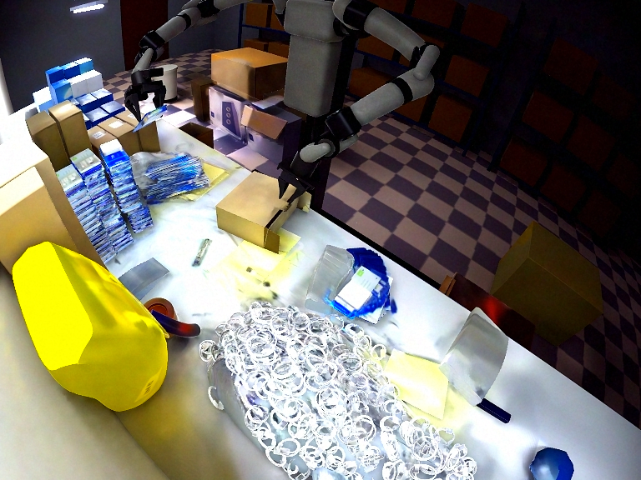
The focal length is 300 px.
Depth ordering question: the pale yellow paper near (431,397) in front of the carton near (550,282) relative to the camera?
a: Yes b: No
a
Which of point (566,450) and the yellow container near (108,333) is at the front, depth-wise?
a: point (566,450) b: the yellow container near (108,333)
b
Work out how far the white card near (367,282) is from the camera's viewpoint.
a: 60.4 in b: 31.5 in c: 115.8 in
b
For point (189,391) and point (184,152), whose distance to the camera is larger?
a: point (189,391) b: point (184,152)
b
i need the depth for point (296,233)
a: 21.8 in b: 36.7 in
b
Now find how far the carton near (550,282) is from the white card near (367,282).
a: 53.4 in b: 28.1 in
a
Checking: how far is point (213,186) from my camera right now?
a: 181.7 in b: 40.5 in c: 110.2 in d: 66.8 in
b
